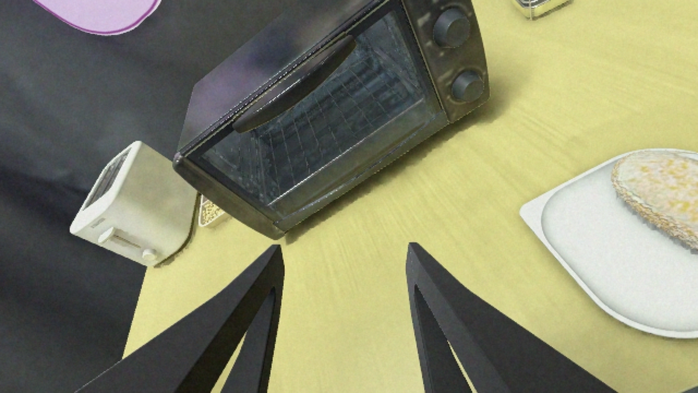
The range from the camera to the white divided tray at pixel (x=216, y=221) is 59.5 centimeters.
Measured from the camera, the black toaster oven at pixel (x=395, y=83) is 34.4 centimeters away.
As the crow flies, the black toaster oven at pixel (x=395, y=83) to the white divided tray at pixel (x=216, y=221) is 44.2 centimeters.
